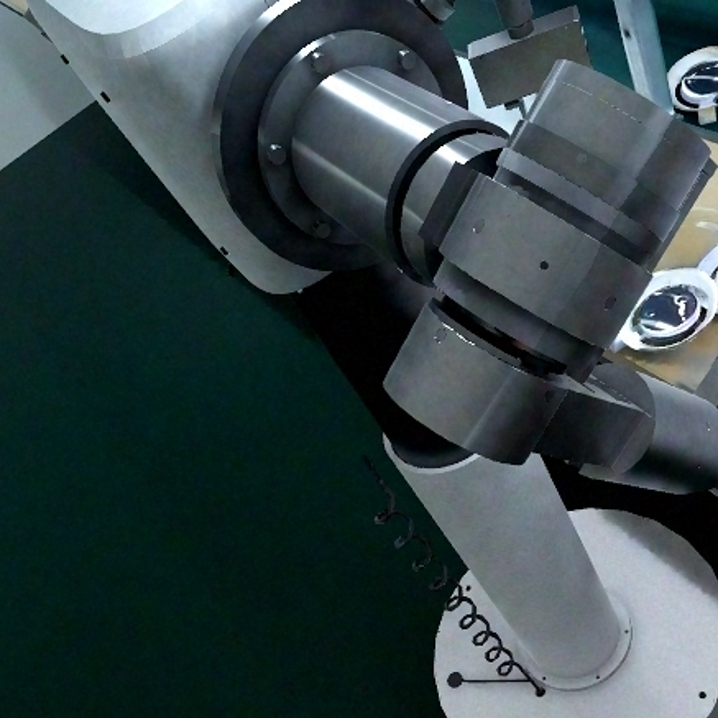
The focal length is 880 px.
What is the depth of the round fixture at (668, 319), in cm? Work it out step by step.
Physical size ≈ 12.9 cm
Opposite edges: (650, 351), (698, 269)
Size in pixels = sqrt((698 - 650)^2 + (351 - 269)^2) = 95 px
Distance = focal length * physical size / size in pixels = 880 * 12.9 / 95 = 119.5 cm
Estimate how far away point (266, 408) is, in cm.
253.9
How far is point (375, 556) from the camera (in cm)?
208.7
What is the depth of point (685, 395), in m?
0.590
